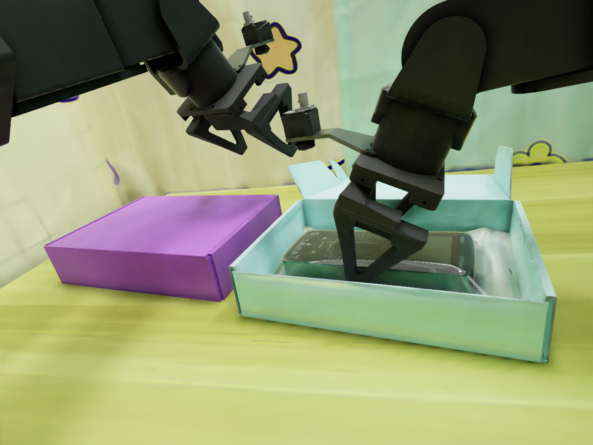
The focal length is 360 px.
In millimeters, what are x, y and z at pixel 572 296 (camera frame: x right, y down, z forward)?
(212, 57, 275)

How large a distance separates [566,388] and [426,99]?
0.190m

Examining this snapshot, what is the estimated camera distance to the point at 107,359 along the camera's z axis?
0.933ft

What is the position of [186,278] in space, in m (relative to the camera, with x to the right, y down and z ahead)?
(-0.104, 0.053, 0.338)

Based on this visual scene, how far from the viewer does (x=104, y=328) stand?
324 millimetres

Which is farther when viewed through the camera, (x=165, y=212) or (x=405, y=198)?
(x=165, y=212)

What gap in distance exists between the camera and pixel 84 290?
1.294ft

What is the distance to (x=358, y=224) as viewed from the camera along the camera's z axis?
0.860 ft

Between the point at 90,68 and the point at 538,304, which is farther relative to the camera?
the point at 90,68

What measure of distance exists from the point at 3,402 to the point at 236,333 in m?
0.171

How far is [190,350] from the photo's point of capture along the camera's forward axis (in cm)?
28.1

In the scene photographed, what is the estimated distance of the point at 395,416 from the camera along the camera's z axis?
0.672 ft

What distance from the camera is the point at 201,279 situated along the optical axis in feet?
1.087

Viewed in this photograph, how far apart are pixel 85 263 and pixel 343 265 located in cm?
28.0

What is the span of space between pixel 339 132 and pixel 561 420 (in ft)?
0.766

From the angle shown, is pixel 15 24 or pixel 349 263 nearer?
pixel 15 24

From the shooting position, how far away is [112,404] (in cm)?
24.2

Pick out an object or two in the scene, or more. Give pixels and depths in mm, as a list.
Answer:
- light blue mailer box [476, 199]: 347 mm
- purple mailer box [198, 256]: 319 mm
